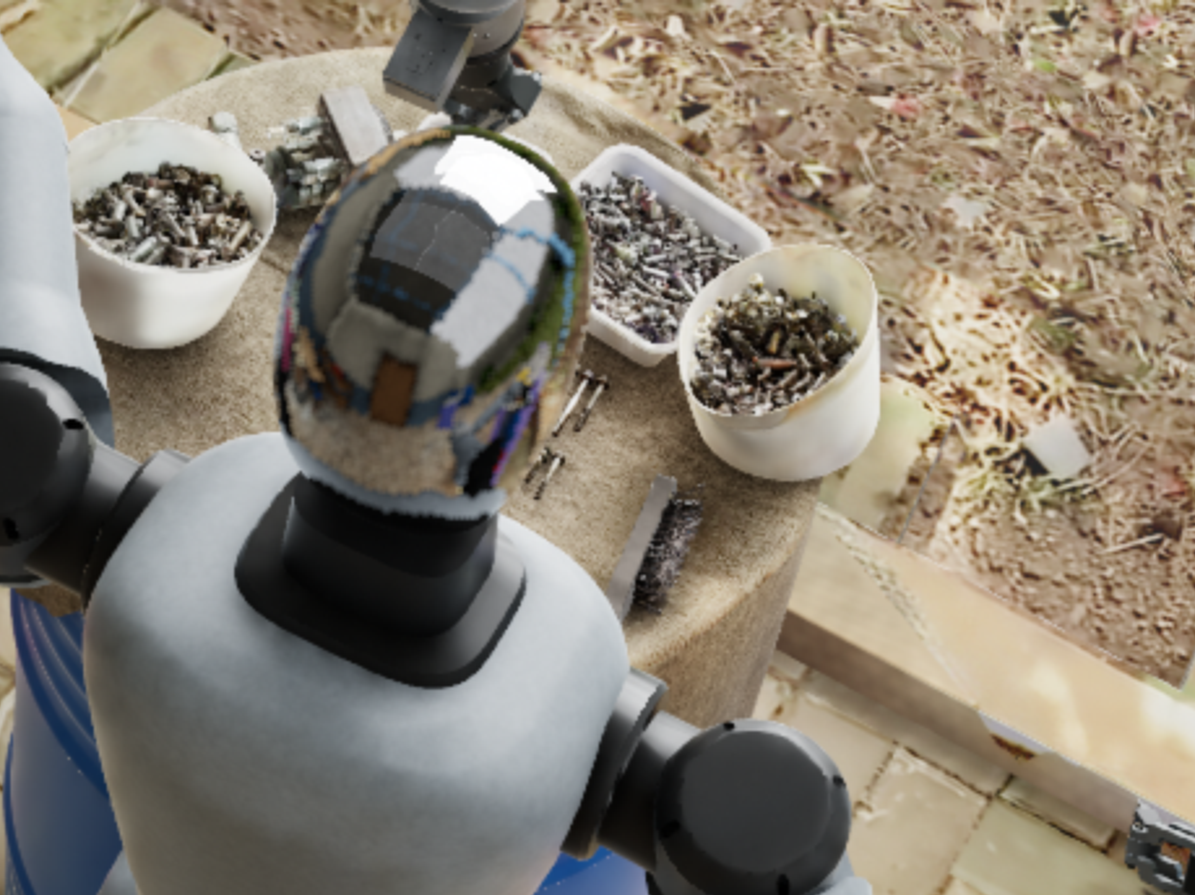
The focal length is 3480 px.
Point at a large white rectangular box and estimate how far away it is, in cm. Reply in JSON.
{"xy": [602, 167], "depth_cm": 253.8}
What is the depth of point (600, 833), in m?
1.802
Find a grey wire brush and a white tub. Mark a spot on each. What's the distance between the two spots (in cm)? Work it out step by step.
Grey wire brush: at (659, 508), depth ≈ 238.5 cm
White tub: at (839, 425), depth ≈ 240.5 cm
Gap in the image plane ≈ 13.8 cm
Depth gap = 240.5 - 238.5 = 2.0 cm
Distance = √(gap in the image plane² + depth gap²) = √(13.8² + 2.0²) = 13.9 cm
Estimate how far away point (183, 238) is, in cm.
239.8
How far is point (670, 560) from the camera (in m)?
2.371
